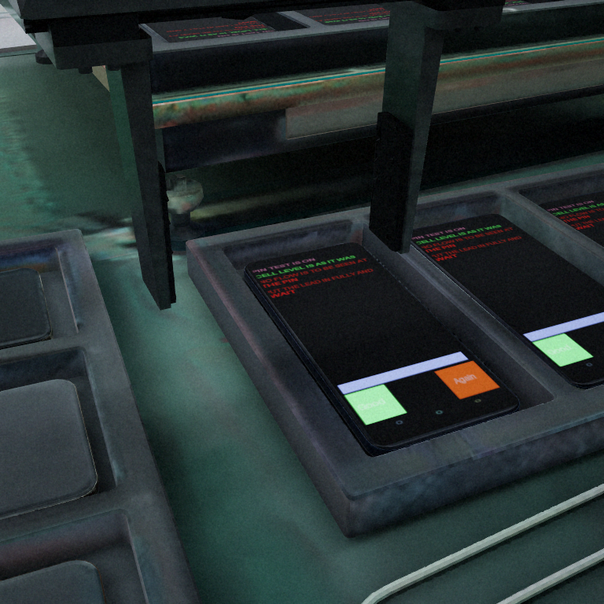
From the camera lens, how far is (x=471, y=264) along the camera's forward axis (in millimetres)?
416

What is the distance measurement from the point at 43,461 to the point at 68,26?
0.542 ft

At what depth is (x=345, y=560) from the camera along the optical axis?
0.874ft

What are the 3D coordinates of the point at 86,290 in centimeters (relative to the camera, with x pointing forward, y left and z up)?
(37.3, 10.8, 0.6)

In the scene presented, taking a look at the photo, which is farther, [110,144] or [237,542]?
[110,144]

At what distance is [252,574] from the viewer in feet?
0.86

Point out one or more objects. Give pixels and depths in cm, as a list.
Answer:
- thin light grey strip [523,596]: 25.1 cm

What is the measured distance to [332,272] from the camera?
40.6 centimetres

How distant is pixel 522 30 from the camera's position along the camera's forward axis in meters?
0.49

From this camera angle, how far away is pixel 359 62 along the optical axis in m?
0.45

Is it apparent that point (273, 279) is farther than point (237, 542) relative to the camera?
Yes

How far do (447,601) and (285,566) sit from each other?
2.23 inches

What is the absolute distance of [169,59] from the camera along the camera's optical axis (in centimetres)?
39.5

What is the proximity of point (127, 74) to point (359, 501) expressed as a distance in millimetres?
162

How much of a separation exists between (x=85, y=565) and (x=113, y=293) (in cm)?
19.0

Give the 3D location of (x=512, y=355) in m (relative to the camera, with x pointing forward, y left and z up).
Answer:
(0.335, -0.095, -0.024)

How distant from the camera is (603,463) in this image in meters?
0.31

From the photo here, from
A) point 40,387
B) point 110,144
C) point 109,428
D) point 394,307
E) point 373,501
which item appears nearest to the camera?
point 373,501
